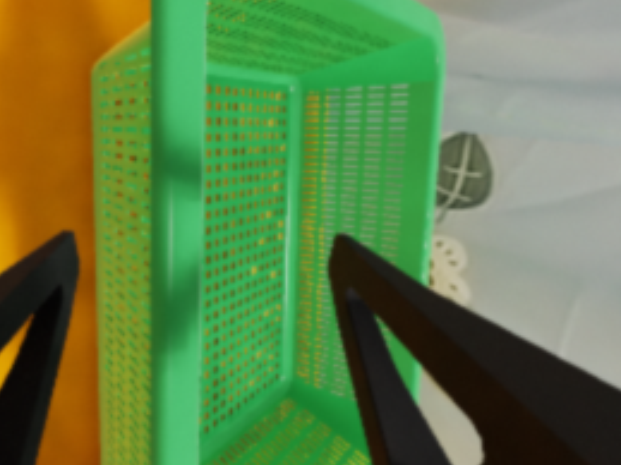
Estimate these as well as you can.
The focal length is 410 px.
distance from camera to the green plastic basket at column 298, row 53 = 26cm
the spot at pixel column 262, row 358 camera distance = 36cm
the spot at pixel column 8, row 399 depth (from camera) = 8cm
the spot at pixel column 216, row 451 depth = 31cm
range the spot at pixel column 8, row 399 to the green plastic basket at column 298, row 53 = 24cm
